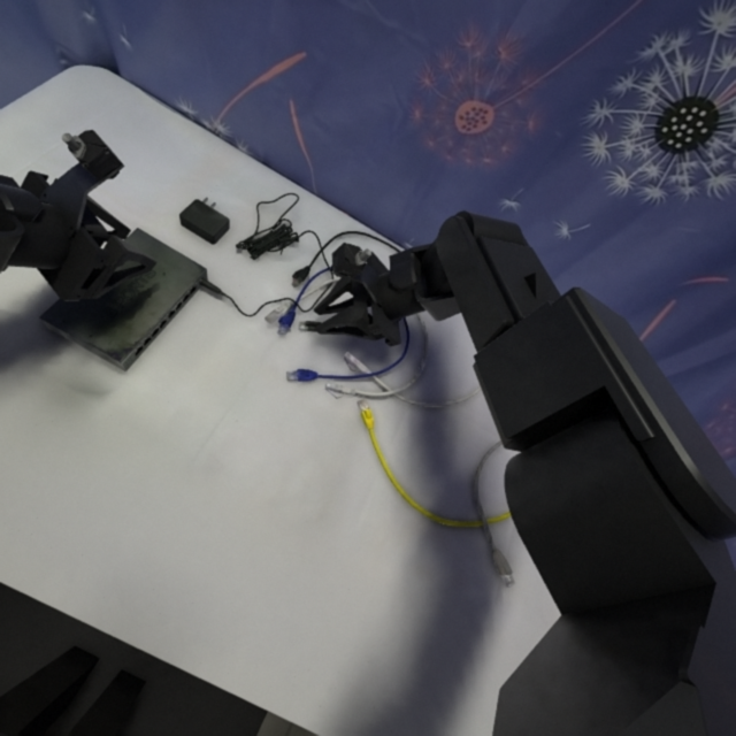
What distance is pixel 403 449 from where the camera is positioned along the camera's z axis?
54.4 cm

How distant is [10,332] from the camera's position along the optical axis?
0.456 meters

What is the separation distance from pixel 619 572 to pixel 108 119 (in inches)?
30.88

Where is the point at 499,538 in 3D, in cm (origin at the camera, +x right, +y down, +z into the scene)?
(17.0, 22.1, 53.8)

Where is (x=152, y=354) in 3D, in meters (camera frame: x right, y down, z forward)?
(-0.256, -0.016, 0.493)

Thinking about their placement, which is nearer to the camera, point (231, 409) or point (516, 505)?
point (516, 505)

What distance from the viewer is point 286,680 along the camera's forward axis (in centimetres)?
41.5

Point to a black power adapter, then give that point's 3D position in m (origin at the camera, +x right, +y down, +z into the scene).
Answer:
[204,223], at (-0.219, -0.193, 0.556)

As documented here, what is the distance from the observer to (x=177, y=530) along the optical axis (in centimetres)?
43.4

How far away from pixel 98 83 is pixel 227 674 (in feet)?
2.599

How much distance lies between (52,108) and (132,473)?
1.718ft

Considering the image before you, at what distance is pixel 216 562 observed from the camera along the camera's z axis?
43.4cm

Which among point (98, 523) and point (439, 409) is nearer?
point (98, 523)

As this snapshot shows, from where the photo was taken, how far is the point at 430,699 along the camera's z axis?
1.464 ft

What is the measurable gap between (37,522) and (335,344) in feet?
1.215

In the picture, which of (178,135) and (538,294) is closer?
(538,294)

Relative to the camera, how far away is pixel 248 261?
0.578m

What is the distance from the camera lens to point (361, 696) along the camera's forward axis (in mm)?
429
